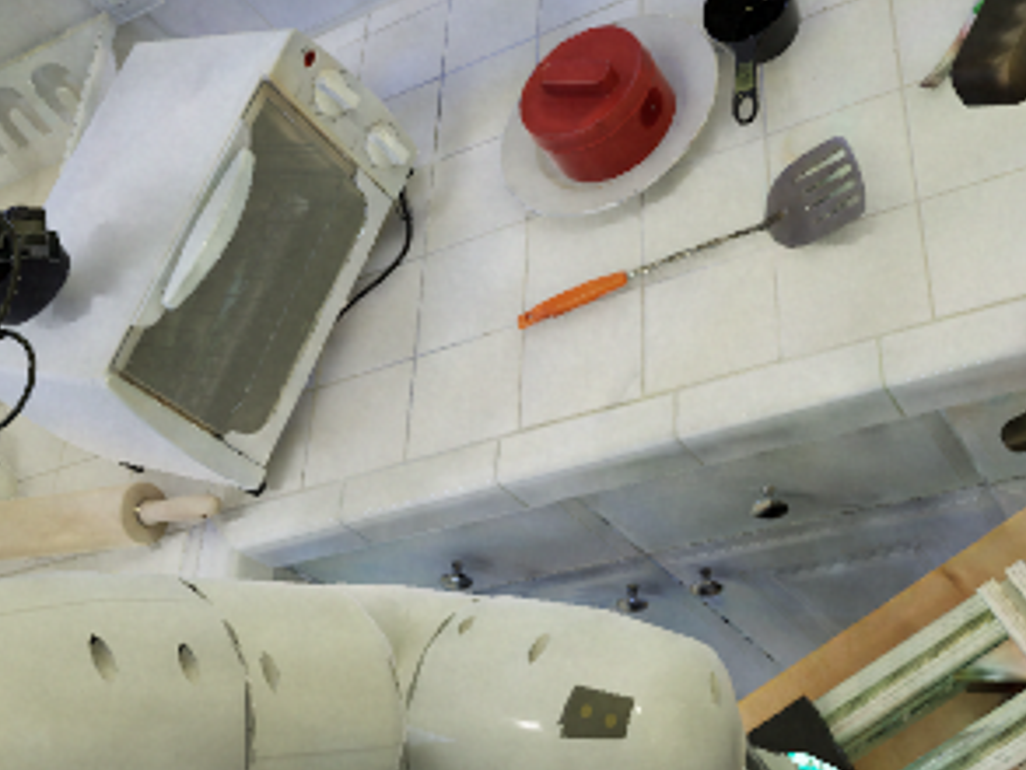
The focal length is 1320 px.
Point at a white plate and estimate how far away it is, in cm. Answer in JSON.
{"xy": [695, 82], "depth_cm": 109.9}
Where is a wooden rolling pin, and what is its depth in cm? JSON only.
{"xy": [26, 526], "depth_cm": 123.0}
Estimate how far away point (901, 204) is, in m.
0.96
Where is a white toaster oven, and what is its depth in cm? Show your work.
Position in the image: (204, 295)
Edges: (103, 457), (301, 33)
Span in pixels = √((301 - 103)² + (457 - 33)²) = 468 px
Actual span ≈ 40.9 cm
Depth = focal length · actual span / span in pixels = 1320 · 40.9 / 468 = 115.4 cm
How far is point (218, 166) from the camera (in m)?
1.07
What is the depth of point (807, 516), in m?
1.10
